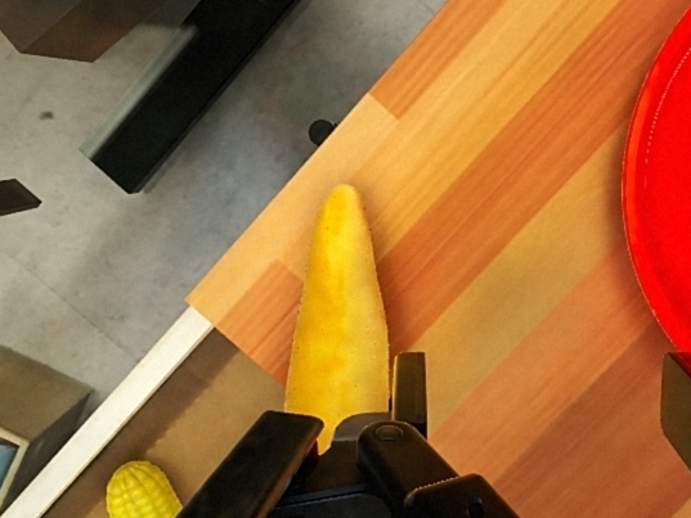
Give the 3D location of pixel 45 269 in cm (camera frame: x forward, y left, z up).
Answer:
(87.5, 39.0, -0.7)

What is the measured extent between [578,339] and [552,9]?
12.2 centimetres

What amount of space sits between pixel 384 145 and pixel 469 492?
0.15m

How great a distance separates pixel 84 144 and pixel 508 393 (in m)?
0.70

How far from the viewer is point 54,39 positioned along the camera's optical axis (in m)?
0.68

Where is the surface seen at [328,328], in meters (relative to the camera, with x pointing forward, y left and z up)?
(0.212, 0.004, -0.022)

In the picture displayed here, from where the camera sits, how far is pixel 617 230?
21.9 cm

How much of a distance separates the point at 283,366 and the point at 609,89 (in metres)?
0.16

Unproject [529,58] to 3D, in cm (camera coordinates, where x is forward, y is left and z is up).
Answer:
(20.8, -6.6, 7.2)

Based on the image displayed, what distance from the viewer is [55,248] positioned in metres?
0.87

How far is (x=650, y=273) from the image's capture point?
0.21 meters

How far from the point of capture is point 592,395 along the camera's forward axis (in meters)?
0.23

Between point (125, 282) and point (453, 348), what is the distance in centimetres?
70.8

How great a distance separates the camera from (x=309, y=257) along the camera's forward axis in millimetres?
220

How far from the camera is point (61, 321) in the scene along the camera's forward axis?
2.921 ft

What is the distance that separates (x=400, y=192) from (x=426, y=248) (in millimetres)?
23

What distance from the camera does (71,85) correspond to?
81.2 centimetres

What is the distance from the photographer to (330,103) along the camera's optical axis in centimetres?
77.7
